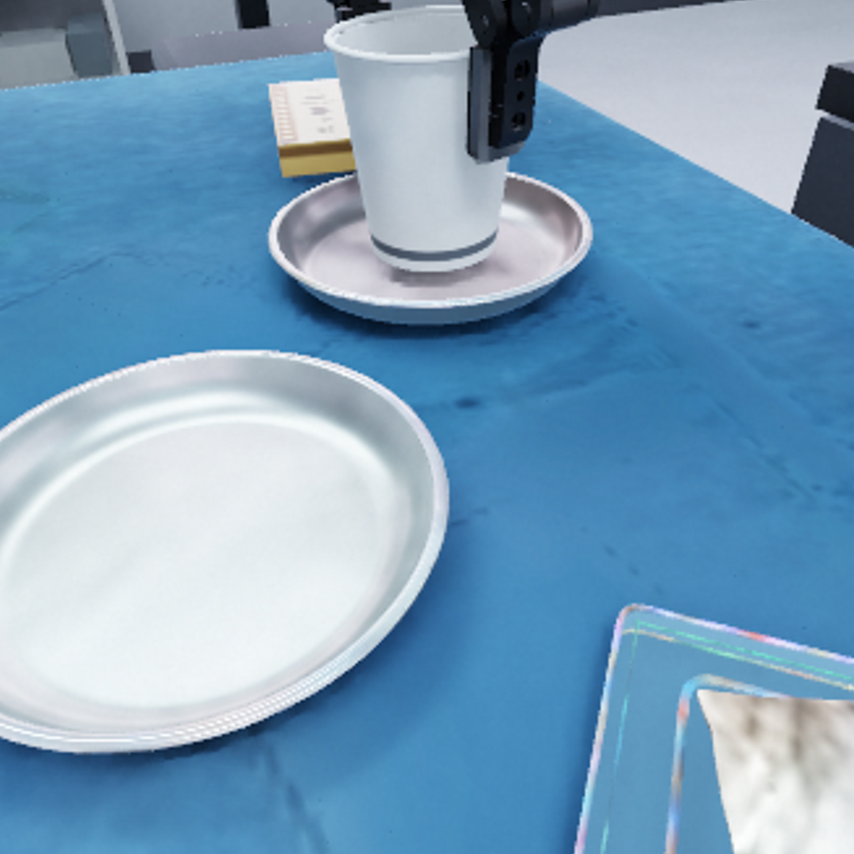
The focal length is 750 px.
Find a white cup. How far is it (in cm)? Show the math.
Pixel: (455, 199)
Opposite edges: (395, 10), (455, 268)
Apparent size = sqrt((455 - 395)^2 + (268 - 10)^2) = 265 px
True size: about 10.5 cm
Distance = focal length * true size / apparent size = 750 * 10.5 / 265 = 29.7 cm
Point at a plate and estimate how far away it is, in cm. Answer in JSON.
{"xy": [301, 510], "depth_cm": 21.4}
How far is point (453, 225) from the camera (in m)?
0.29
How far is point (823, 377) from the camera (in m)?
0.26
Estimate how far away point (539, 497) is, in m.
0.22
